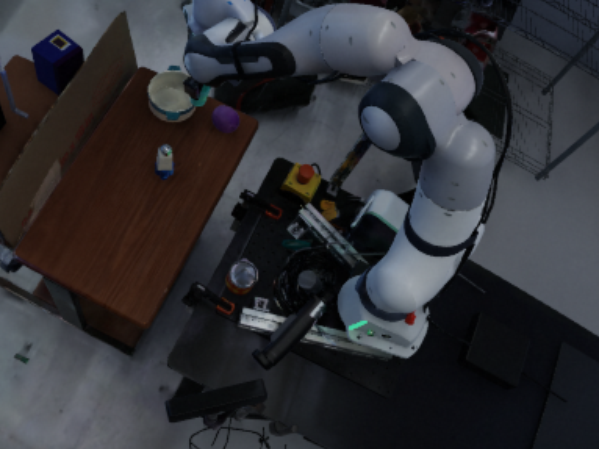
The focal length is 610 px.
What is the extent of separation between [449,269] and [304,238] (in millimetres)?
510

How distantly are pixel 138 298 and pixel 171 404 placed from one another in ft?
1.193

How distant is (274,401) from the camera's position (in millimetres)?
1318

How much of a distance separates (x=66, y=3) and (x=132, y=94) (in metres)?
1.305

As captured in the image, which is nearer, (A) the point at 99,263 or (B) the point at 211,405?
(B) the point at 211,405

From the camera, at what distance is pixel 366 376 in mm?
1381

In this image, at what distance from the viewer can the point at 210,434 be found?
1925 millimetres

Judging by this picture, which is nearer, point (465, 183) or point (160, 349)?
point (465, 183)

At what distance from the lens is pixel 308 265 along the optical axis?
1.418 m

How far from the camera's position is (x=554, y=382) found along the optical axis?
150.8cm

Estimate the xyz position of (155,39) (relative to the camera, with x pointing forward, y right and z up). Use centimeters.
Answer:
(245.8, -59.0, 78.7)

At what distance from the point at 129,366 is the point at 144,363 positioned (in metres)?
0.054

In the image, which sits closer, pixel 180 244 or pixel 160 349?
pixel 180 244

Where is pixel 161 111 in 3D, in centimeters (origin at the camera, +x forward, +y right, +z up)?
(140.9, -32.2, 26.9)

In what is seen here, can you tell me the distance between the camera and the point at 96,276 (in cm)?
127.0

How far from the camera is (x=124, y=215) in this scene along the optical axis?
133.9cm

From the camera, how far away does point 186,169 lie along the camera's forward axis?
1421 millimetres

